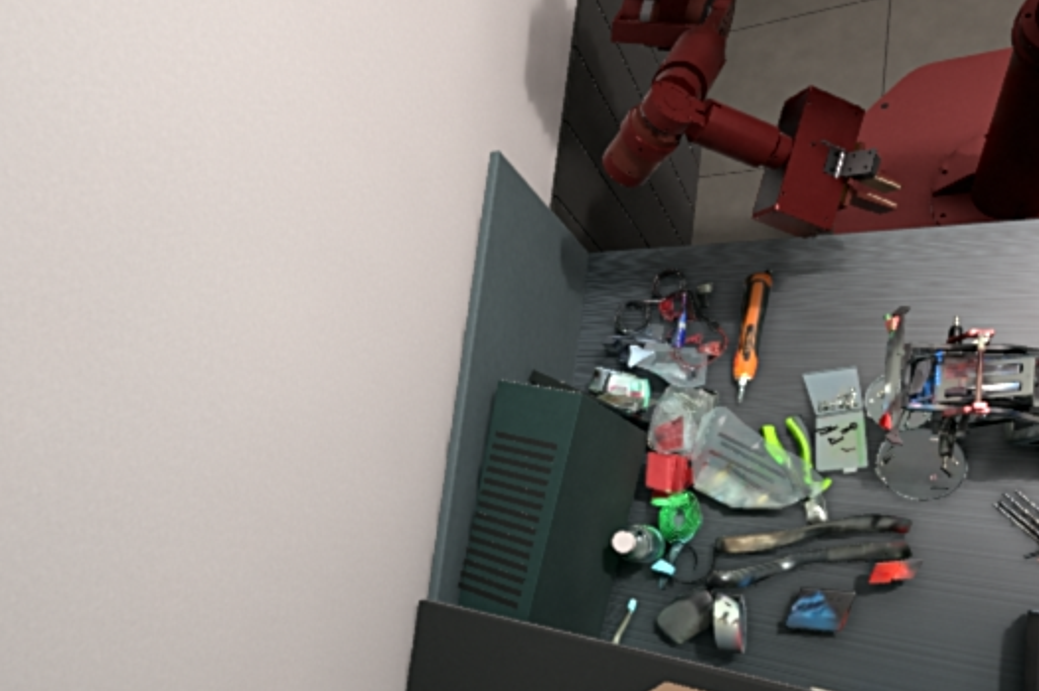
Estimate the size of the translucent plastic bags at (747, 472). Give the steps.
Actual size ≈ 14.4 cm
Edge pixels: (696, 438), (792, 503)
Apparent size = √((792 − 696)² + (503 − 438)²) = 116 px
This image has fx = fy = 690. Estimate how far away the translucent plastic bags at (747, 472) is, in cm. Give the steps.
Depth = focal length × actual size / apparent size = 690 × 14.4 / 116 = 85.7 cm
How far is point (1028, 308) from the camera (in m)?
0.800
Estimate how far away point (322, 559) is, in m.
0.639
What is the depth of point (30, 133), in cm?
39.7
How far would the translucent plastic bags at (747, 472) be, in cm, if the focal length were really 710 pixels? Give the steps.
Depth = focal length × actual size / apparent size = 710 × 14.4 / 116 = 88.1 cm
